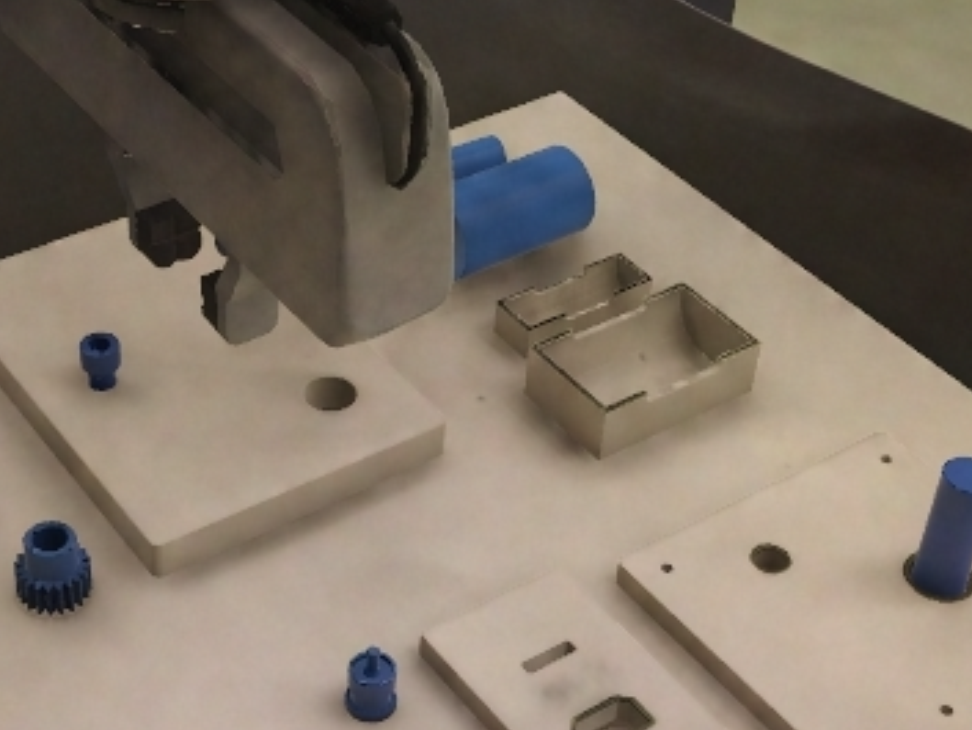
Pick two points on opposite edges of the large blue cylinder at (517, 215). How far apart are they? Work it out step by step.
Actual span ≈ 3.2 cm
Edge pixels: (497, 165), (531, 250)
Apparent span = √((531 − 497)² + (250 − 165)²) = 92 px
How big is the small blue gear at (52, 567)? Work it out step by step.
Actual span ≈ 2.5 cm
Edge pixels: (48, 520), (56, 608)
Apparent span = √((56 − 48)² + (608 − 520)²) = 88 px
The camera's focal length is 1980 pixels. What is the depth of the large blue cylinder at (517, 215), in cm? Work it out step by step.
Depth = focal length × actual span ÷ apparent span = 1980 × 3.2 ÷ 92 = 68.9 cm
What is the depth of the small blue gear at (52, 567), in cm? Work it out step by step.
Depth = focal length × actual span ÷ apparent span = 1980 × 2.5 ÷ 88 = 56.2 cm
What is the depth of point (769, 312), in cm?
68.9
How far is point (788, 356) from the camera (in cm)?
67.1
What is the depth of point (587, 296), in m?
0.690
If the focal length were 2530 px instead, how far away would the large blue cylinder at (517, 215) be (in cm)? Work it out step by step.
Depth = focal length × actual span ÷ apparent span = 2530 × 3.2 ÷ 92 = 88.0 cm
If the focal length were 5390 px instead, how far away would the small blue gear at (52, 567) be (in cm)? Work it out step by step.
Depth = focal length × actual span ÷ apparent span = 5390 × 2.5 ÷ 88 = 153.1 cm
